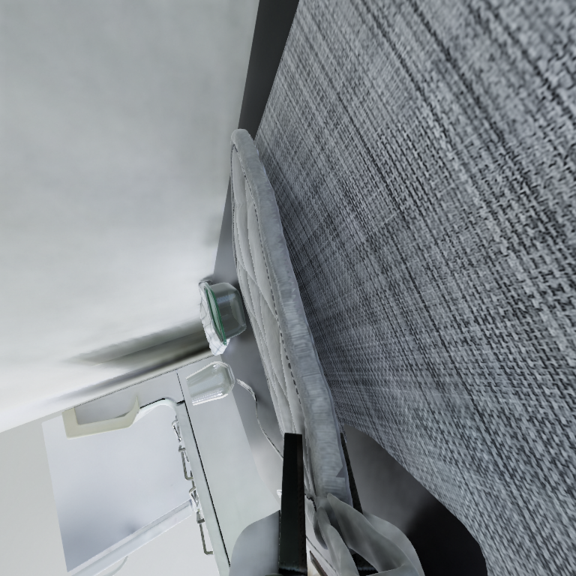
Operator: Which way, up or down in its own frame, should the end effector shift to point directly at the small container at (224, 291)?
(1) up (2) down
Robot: 2
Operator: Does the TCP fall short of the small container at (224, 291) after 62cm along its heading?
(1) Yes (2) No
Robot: 2
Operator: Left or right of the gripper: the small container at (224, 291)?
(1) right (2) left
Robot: 2
